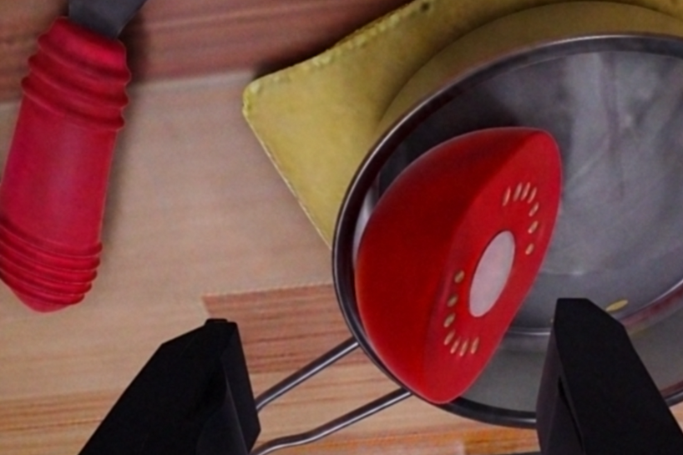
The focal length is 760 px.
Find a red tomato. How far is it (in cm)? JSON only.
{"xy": [467, 277], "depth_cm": 13.8}
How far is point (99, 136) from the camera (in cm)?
15.6
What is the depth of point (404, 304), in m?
0.133
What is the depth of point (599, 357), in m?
0.110
